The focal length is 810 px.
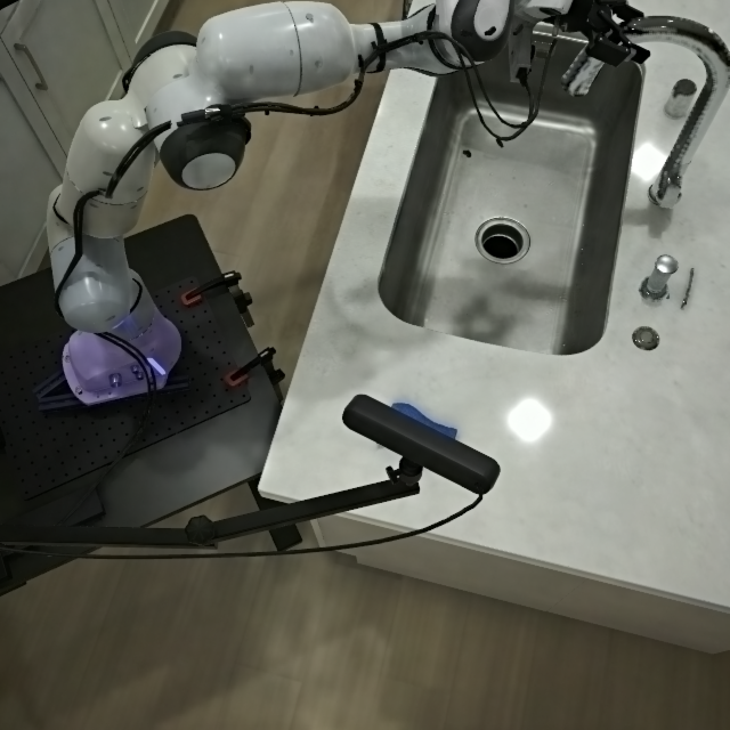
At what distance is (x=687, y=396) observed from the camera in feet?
4.428

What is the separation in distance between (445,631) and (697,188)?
4.057 ft

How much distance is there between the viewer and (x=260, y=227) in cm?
262.4

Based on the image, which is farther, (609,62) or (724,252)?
(724,252)

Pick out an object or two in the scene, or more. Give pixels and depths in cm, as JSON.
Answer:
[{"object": "grey soap dispenser", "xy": [655, 281], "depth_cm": 139.2}, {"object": "chrome faucet", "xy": [635, 30], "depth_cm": 118.6}, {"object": "small cylinder", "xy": [678, 104], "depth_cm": 155.7}]

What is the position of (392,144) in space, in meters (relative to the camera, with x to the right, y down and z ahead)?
(0.054, -0.430, 1.583)

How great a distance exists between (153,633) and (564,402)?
132.4 centimetres

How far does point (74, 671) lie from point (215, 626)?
1.207ft

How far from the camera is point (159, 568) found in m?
2.180

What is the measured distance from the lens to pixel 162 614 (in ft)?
6.989

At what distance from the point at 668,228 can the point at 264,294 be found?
1350 millimetres

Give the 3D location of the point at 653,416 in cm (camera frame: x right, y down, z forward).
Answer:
(47.3, 8.5, 133.6)

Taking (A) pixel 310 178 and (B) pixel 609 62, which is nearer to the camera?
(B) pixel 609 62

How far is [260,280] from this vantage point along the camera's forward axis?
8.341 ft

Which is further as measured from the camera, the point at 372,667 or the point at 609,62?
the point at 372,667

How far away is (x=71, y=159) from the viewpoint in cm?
105.5

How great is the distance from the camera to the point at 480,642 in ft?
6.822

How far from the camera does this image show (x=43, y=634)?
2.117 m
